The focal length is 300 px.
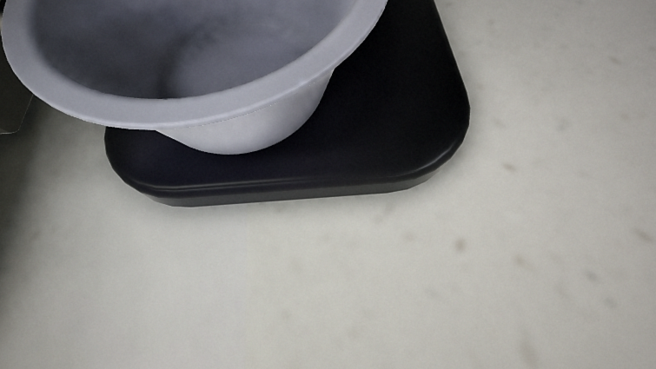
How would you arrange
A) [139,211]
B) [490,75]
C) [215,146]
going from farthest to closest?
[490,75] → [139,211] → [215,146]

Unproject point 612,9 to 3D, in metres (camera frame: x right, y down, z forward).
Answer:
(0.108, -0.068, 0.124)

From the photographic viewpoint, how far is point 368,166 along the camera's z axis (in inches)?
3.19

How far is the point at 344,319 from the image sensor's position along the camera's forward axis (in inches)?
3.17

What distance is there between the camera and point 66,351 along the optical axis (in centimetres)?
7.5

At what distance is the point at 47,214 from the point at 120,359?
0.053 meters

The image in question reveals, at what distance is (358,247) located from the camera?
0.087m

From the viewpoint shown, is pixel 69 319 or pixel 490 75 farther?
pixel 490 75

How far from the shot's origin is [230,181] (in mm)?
79

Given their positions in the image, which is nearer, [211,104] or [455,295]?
[211,104]

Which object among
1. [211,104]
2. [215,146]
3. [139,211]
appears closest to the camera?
[211,104]

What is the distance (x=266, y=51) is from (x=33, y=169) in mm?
91

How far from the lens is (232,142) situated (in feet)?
0.221

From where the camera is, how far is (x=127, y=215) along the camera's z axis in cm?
8.9

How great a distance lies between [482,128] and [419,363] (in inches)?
2.85

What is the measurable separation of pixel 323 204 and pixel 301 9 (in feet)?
0.195

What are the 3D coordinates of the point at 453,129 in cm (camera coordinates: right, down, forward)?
(3.4, -1.5, 8.6)

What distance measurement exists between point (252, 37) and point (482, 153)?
83 millimetres

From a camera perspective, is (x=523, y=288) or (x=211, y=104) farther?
(x=523, y=288)

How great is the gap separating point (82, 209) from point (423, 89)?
11.3 centimetres

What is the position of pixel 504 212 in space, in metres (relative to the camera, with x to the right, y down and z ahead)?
(0.050, 0.008, 0.092)

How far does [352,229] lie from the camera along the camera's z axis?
0.089m

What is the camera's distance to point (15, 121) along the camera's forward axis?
0.308ft
